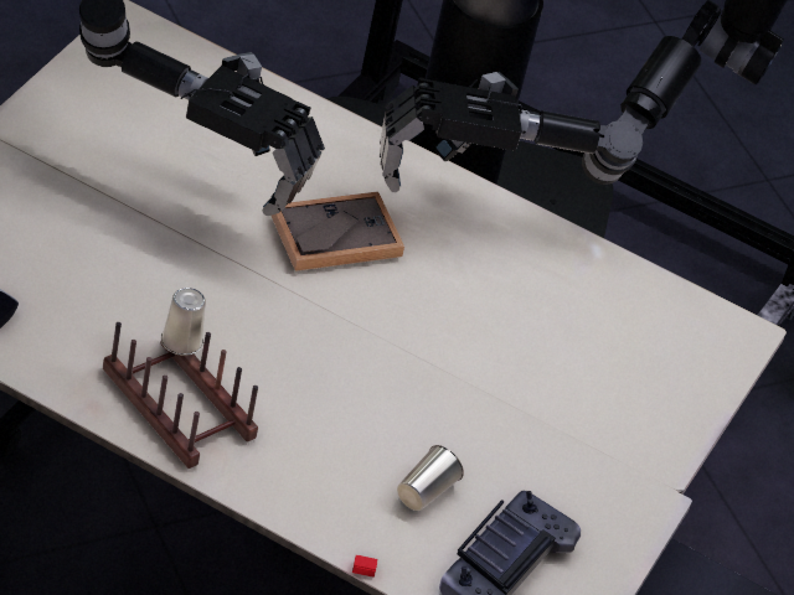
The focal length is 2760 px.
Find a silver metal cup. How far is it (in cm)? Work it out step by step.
Position in the image: (190, 304)
Opposite edges: (180, 355), (185, 287)
Span in the image = sqrt((185 - 180)^2 + (355 - 287)^2) = 68 px
Physical span: about 9.8 cm
Depth = focal length * physical span / span in the image = 2760 * 9.8 / 68 = 397.8 cm
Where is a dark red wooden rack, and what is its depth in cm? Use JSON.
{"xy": [200, 377], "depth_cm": 386.2}
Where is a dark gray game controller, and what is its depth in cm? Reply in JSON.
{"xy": [516, 534], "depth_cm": 374.7}
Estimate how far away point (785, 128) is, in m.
5.709
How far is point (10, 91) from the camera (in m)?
5.398
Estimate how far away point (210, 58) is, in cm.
437.8
